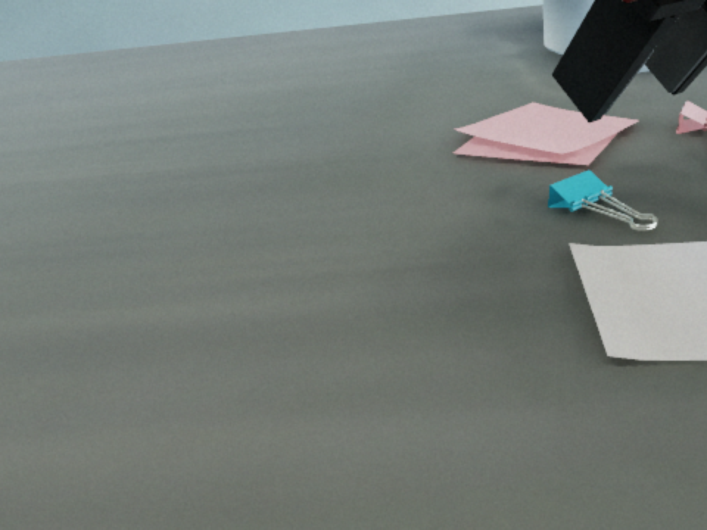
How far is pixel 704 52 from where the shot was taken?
264 mm

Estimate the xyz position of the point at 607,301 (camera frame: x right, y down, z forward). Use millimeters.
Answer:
(83, 12, 208)

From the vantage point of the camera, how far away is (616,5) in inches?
9.26

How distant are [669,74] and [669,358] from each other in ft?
0.520

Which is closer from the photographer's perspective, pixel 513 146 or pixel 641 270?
pixel 641 270

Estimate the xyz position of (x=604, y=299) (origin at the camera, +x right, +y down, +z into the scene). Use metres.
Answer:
(0.082, 0.011, 0.209)

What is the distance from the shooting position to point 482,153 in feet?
1.140

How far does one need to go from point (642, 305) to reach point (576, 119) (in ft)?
0.654

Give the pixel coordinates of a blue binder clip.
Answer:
[581, 190]

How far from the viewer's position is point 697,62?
0.270 m

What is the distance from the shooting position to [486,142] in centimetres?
36.3

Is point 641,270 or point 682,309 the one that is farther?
point 641,270

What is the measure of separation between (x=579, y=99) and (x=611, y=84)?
0.063 feet

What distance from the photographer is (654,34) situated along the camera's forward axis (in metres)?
0.226

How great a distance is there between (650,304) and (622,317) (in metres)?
0.013

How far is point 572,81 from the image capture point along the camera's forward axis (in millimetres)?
268

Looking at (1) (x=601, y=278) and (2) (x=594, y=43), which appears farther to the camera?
(2) (x=594, y=43)

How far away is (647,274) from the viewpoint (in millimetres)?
222
